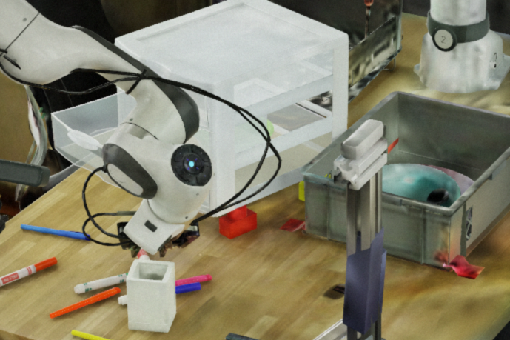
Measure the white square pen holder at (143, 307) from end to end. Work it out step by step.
Actual span ≈ 11.6 cm
Endpoints: (150, 260), (152, 330)
Span in pixels = sqrt((152 - 150)^2 + (330 - 260)^2) = 70 px
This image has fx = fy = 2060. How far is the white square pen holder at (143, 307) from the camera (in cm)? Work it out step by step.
Depth = focal length * actual span / span in pixels = 2060 * 11.6 / 70 = 341.4 cm
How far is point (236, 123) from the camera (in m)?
3.540
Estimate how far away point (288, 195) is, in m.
3.771
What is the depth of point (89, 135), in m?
3.517
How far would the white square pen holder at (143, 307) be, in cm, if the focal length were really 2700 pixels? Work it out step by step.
Depth = focal length * actual span / span in pixels = 2700 * 11.6 / 70 = 447.4 cm
